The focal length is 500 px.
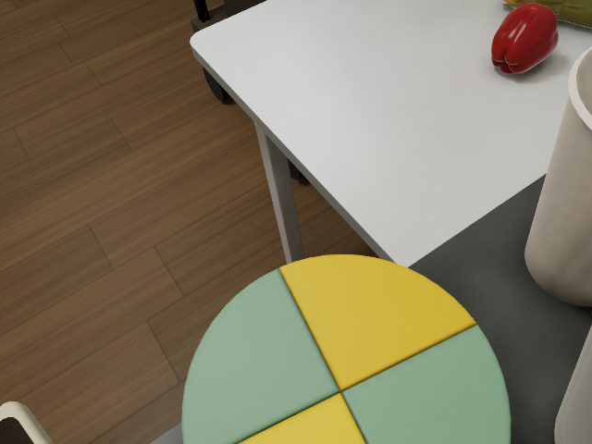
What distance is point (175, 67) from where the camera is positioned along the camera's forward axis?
2025 mm

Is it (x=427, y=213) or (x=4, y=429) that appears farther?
(x=427, y=213)

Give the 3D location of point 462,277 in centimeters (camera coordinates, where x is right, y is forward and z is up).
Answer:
(6.5, 19.4, -2.1)

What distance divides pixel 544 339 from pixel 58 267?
1553 millimetres

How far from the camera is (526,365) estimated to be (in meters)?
0.172

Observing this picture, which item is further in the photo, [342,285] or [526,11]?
[526,11]

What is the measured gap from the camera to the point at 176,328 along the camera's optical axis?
1.347m

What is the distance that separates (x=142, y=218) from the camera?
62.25 inches

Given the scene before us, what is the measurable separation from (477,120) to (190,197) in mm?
1126

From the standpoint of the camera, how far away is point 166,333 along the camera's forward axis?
1.342 metres

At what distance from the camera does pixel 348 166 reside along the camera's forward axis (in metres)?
0.625

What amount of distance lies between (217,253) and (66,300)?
0.447 metres

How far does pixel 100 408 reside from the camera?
124.2 cm

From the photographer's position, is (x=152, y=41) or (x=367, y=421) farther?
(x=152, y=41)

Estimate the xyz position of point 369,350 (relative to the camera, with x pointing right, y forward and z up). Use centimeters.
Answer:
(2.0, 13.5, -3.5)

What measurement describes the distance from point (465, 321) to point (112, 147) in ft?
5.957

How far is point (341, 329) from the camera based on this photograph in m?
0.139
